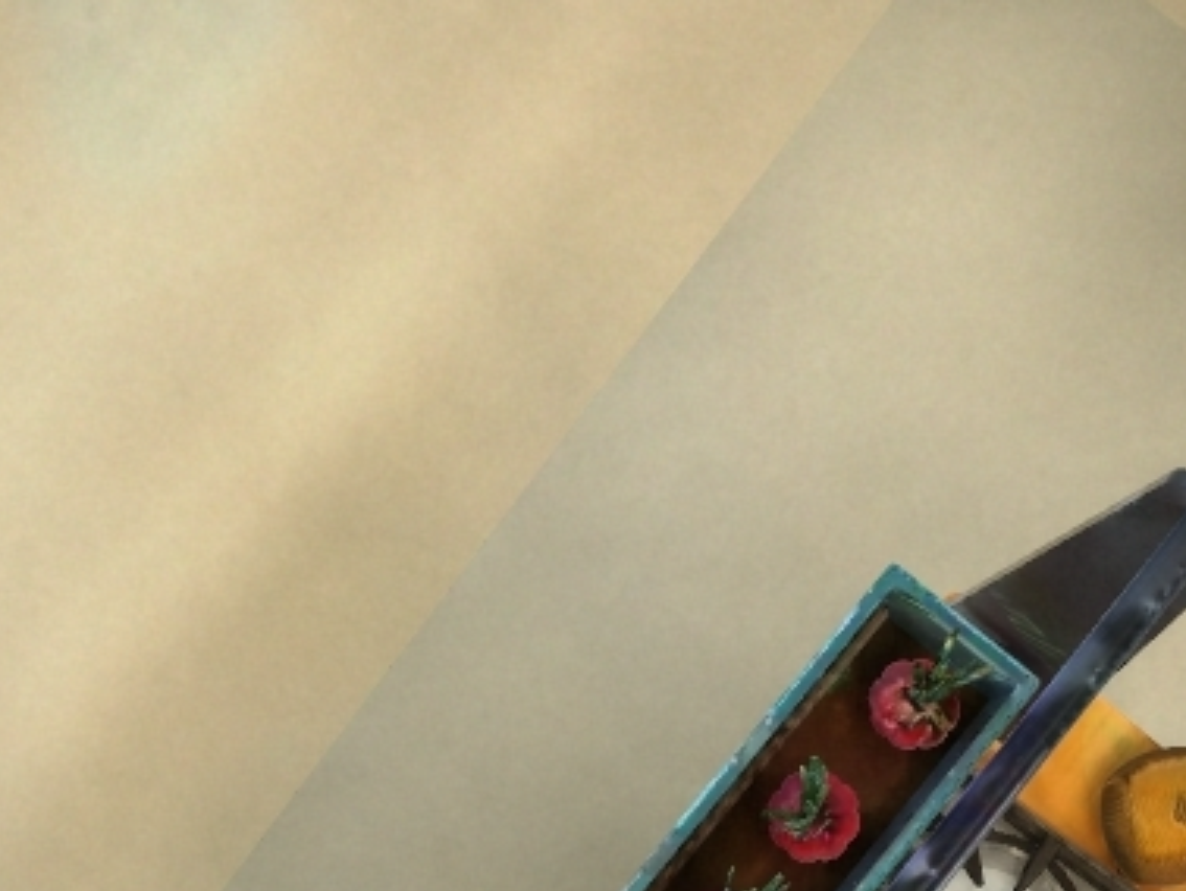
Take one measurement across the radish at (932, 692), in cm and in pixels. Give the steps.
Physical size ≈ 4.1 cm
Edges: (902, 662), (958, 717)
Size in the image = sqrt((958 - 902)^2 + (717 - 662)^2) = 78 px
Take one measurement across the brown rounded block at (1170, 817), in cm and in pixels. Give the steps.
Physical size ≈ 7.6 cm
Edges: (1170, 746), (1170, 883)
Size in the image = 883 - 746 = 137 px
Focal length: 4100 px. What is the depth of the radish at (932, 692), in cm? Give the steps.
Distance = focal length * physical size / size in the image = 4100 * 4.1 / 78 = 215.5 cm
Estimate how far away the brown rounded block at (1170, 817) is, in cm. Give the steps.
Distance = focal length * physical size / size in the image = 4100 * 7.6 / 137 = 227.4 cm
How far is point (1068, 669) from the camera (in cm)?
180.5
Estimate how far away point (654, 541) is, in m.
2.910
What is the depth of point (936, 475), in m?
2.944
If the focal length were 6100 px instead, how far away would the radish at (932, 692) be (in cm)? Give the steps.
Distance = focal length * physical size / size in the image = 6100 * 4.1 / 78 = 320.6 cm
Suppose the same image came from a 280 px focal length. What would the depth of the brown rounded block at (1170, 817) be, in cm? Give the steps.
Distance = focal length * physical size / size in the image = 280 * 7.6 / 137 = 15.5 cm
